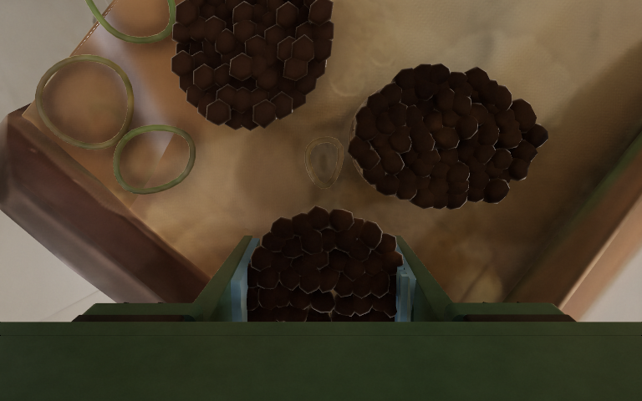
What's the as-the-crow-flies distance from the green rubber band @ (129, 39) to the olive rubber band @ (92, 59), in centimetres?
1.9 cm

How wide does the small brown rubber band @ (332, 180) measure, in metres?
0.017 m

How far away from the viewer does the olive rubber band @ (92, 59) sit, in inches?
7.9 in

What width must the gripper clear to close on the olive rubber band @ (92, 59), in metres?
0.044 m

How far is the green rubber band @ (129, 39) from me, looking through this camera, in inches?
7.8 in

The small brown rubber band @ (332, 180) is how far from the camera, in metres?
0.212 m

